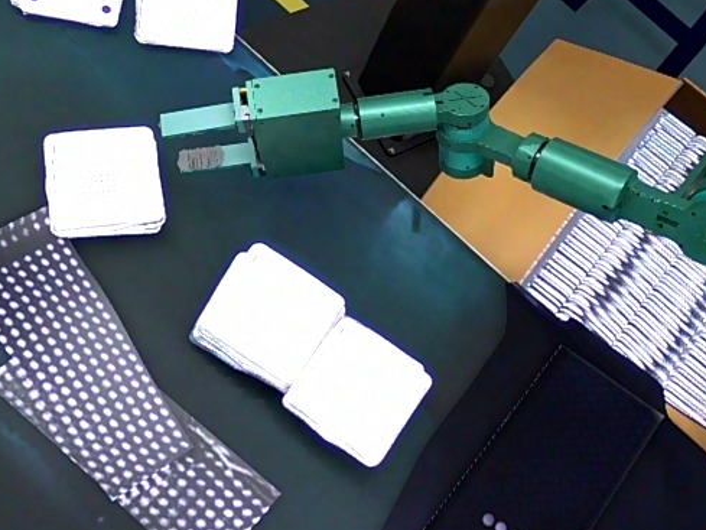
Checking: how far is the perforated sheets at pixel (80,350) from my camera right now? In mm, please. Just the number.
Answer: 947
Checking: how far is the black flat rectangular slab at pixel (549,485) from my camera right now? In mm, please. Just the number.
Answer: 1011
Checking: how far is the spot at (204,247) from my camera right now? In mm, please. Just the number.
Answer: 1019
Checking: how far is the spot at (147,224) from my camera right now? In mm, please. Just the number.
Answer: 969
